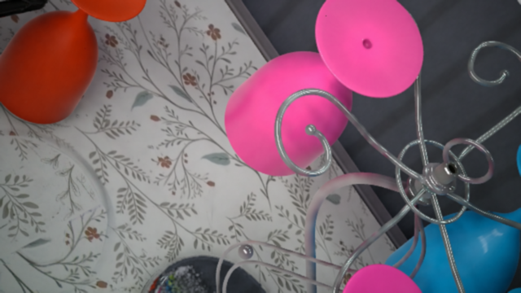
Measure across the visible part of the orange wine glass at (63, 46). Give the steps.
True size ≈ 7.1 cm
Edges: (27, 21), (96, 68)
Apparent size = √((96 - 27)² + (68 - 21)²) = 83 px
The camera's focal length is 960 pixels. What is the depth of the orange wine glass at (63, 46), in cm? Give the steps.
Depth = focal length × true size / apparent size = 960 × 7.1 / 83 = 82.1 cm
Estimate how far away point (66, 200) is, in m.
0.855
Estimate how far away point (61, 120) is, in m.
0.885
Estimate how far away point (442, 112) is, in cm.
98.7
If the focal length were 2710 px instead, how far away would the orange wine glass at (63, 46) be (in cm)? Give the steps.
Depth = focal length × true size / apparent size = 2710 × 7.1 / 83 = 231.8 cm
